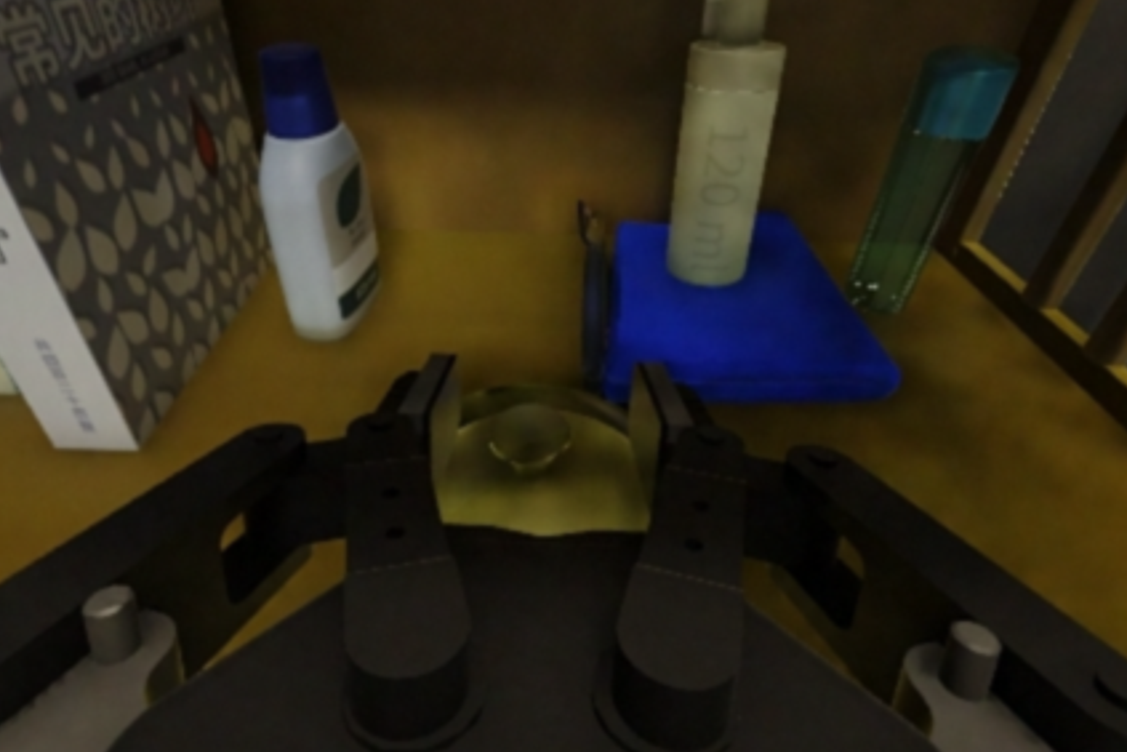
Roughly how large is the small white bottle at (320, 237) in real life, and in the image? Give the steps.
True span: about 10.2 cm
Edges: (305, 138), (337, 341)
Span in the image = sqrt((337 - 305)^2 + (341 - 138)^2) = 206 px
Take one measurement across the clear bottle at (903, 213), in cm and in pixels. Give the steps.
True span: about 10.2 cm
Edges: (859, 308), (940, 136)
Span in the image = sqrt((940 - 859)^2 + (308 - 136)^2) = 190 px
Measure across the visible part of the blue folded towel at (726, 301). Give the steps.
True span: about 13.7 cm
Edges: (584, 301), (846, 301)
Span in the image = 846 - 584 = 262 px
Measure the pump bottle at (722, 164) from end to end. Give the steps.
True span: about 10.6 cm
Edges: (709, 287), (731, 91)
Span in the image = sqrt((731 - 709)^2 + (287 - 91)^2) = 197 px
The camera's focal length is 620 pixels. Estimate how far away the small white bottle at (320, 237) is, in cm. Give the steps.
Distance = focal length * true span / span in the image = 620 * 10.2 / 206 = 30.7 cm
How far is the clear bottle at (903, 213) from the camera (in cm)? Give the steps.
Distance = focal length * true span / span in the image = 620 * 10.2 / 190 = 33.3 cm
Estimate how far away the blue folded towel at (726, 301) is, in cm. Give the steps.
Distance = focal length * true span / span in the image = 620 * 13.7 / 262 = 32.4 cm
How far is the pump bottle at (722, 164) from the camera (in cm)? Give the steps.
Distance = focal length * true span / span in the image = 620 * 10.6 / 197 = 33.4 cm
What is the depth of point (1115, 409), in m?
0.29
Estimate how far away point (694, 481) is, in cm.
9.2
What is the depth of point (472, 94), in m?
0.37
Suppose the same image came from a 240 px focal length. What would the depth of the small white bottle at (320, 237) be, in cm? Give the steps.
Distance = focal length * true span / span in the image = 240 * 10.2 / 206 = 11.9 cm
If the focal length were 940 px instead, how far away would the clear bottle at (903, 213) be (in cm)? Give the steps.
Distance = focal length * true span / span in the image = 940 * 10.2 / 190 = 50.5 cm
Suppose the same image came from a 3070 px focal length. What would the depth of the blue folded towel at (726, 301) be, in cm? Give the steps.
Distance = focal length * true span / span in the image = 3070 * 13.7 / 262 = 160.5 cm
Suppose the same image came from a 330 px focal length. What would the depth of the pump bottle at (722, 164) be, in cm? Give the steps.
Distance = focal length * true span / span in the image = 330 * 10.6 / 197 = 17.8 cm
